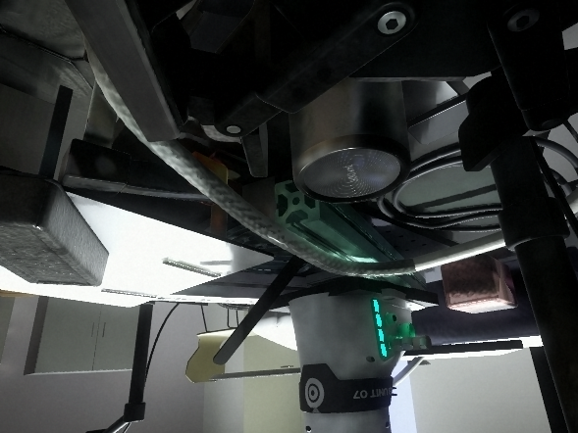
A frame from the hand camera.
<question>Right or left: which way to slide the gripper toward the white board seen at <131, 235>?</question>
<answer>left</answer>
<question>Which way should you move, and how far in each direction, so you point directly at the brownish-pink box seen at <478, 283>?</question>
<answer>right: 8.7 inches; down: 0.4 inches</answer>
<question>Should you shift left or right to be lined up with the dark grey oblong block seen at <42, 236>?</question>
<answer>left</answer>
<question>Distance, please: fingertips to the dark grey cable coil seen at <437, 156>.</question>
<answer>5.2 inches</answer>
<question>Sideways distance, fingertips to the spot at pixel <141, 152>?</question>
<answer>left: 5.6 inches</answer>
<question>Should the TCP slide left or right to align with the spot at pixel <281, 304>?</question>
<answer>left</answer>
<question>hand lined up w/ the spot at pixel <168, 182> to within 2 inches? (yes/no)</question>
<answer>no</answer>
<question>If the end effector travels 8.4 inches straight along where it's pointed, does it stop short of the white board seen at <131, 235>? (yes/no)</question>
<answer>no</answer>
